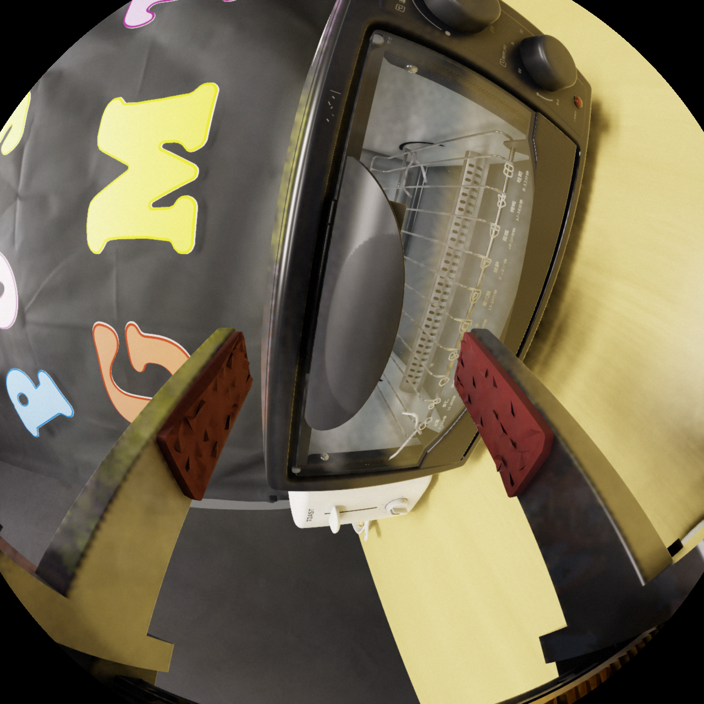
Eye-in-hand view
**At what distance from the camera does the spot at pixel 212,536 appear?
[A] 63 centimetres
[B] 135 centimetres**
[A]

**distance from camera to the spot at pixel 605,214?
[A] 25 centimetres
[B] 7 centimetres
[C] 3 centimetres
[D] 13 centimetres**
[D]

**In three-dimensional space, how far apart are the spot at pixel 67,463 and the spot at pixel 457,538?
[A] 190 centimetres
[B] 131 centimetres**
[B]

